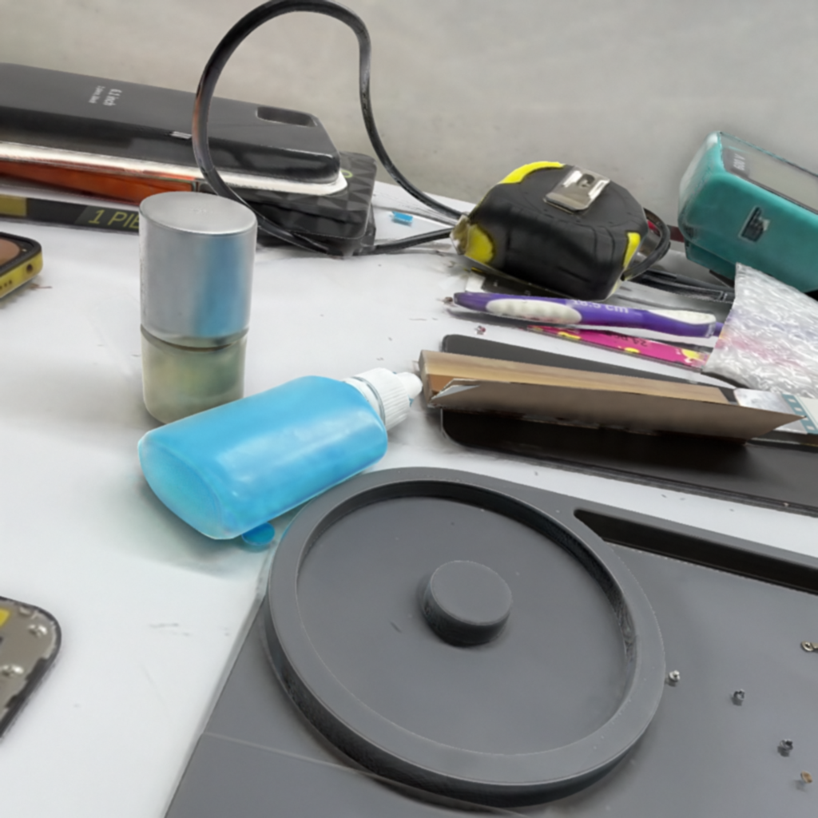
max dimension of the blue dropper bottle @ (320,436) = 0.057 m.
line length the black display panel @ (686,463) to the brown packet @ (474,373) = 0.073 m.
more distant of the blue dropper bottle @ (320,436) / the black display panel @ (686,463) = The black display panel.
